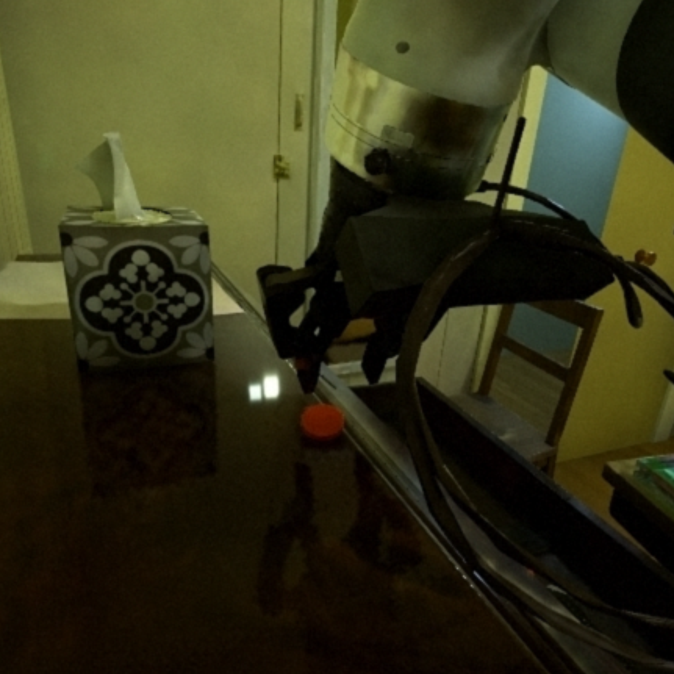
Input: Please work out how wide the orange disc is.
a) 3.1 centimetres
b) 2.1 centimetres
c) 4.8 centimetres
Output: a
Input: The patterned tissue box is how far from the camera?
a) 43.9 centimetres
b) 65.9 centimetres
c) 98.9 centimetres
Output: a
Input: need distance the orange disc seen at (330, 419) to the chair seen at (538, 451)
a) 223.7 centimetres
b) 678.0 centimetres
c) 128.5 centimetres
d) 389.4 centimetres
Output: c
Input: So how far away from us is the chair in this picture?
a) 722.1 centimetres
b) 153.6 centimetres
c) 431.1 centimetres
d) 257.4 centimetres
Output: b
